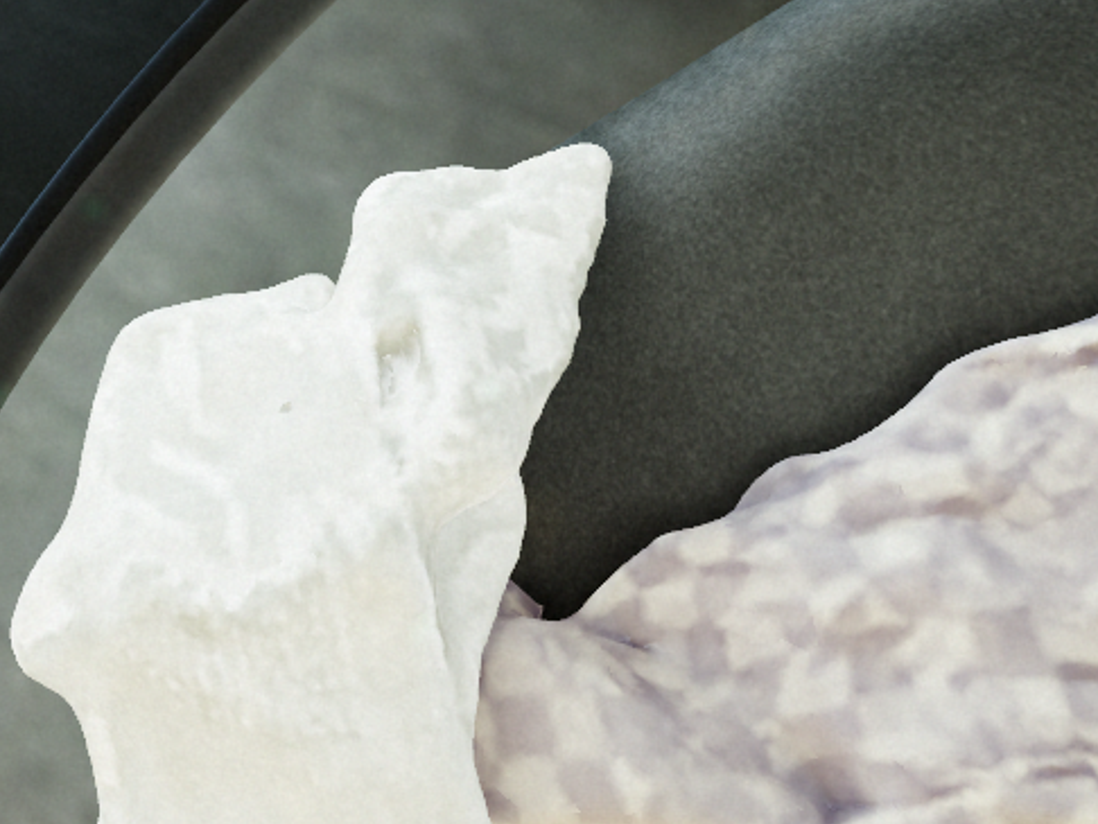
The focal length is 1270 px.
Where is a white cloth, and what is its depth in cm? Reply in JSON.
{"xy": [360, 520], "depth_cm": 30.2}
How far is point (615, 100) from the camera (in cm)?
113.1
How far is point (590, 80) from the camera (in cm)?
114.1
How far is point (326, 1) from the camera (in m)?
0.262
